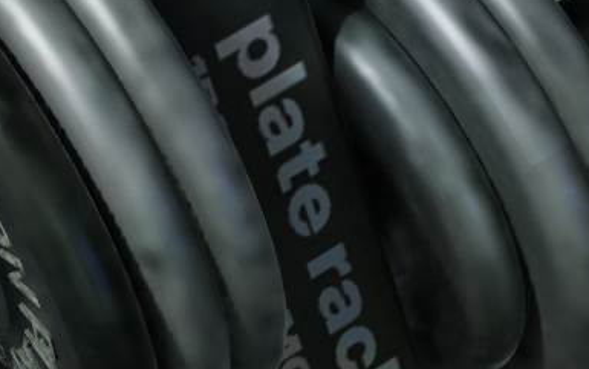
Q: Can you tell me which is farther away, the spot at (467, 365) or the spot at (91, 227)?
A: the spot at (467, 365)
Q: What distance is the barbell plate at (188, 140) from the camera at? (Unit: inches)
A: about 28.1 in
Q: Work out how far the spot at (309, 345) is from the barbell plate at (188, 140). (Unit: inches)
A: about 5.1 in
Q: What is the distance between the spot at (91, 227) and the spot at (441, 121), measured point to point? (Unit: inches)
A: about 4.8 in
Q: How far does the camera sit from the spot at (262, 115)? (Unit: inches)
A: about 31.0 in
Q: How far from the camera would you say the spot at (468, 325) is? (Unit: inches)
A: about 32.0 in
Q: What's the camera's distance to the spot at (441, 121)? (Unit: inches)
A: about 31.0 in
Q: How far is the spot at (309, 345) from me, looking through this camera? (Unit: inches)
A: about 32.6 in
